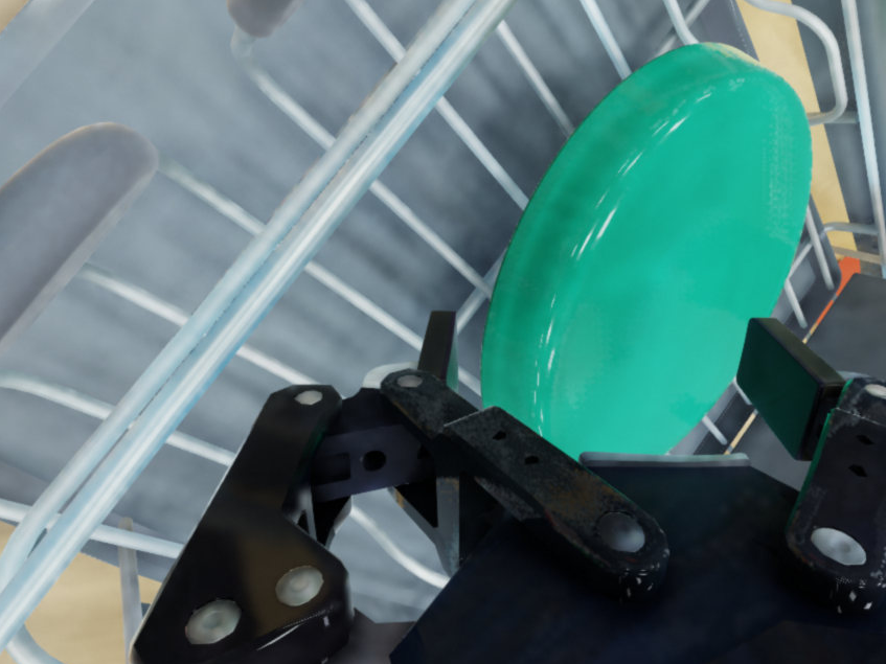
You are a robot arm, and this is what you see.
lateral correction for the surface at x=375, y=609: 8.2 cm left.
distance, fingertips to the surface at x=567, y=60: 11.2 cm.
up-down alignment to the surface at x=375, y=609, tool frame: 14.6 cm down.
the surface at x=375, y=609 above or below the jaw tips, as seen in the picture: Below.
